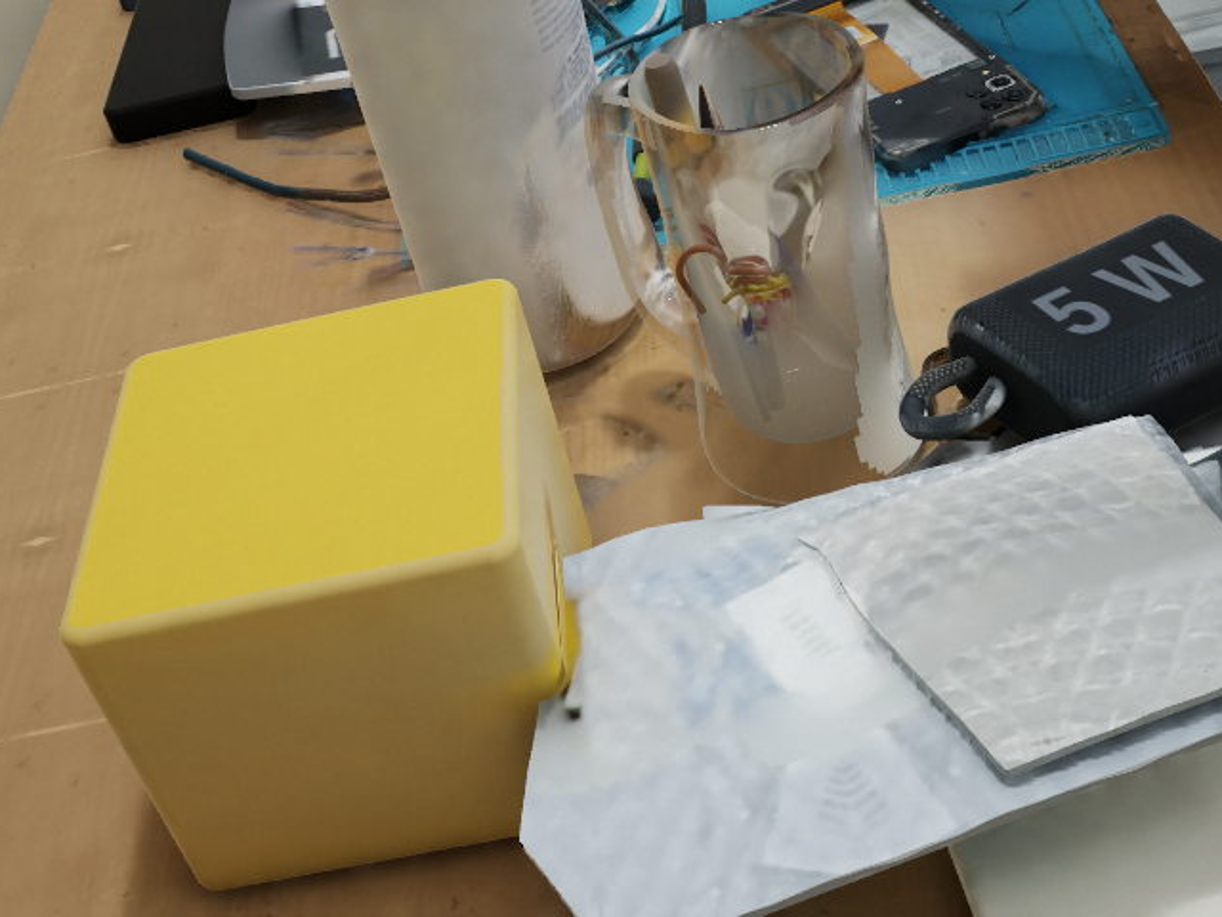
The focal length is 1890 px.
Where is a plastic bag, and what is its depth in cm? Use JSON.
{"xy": [709, 648], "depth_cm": 49.6}
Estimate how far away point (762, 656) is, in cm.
48.9
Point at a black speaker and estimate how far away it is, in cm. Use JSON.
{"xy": [1123, 344], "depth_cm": 57.2}
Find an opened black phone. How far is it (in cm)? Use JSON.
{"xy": [1001, 85], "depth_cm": 76.4}
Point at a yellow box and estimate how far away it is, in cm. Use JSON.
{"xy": [316, 526], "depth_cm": 48.6}
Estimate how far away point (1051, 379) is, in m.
0.569
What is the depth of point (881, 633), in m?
0.480
